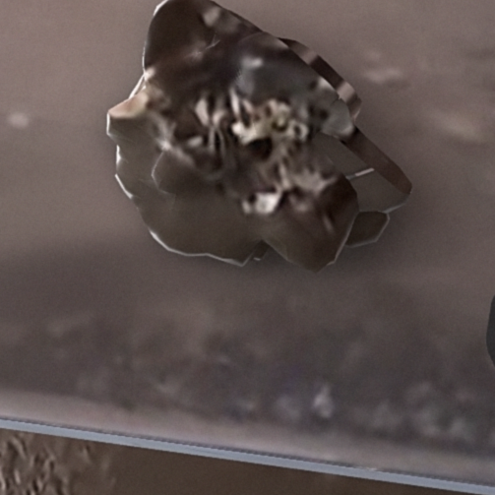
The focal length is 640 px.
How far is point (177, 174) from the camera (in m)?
0.225
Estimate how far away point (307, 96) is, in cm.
20.9
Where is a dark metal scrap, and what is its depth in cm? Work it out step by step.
Location: (242, 177)
Edge pixels: (129, 96), (388, 221)
Span in pixels = sqrt((388 - 129)**2 + (221 - 96)**2) = 288 px
True span ~ 10.4 cm
Distance = focal length * true span / span in pixels = 640 * 10.4 / 288 = 23.1 cm
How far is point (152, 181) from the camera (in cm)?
23.8
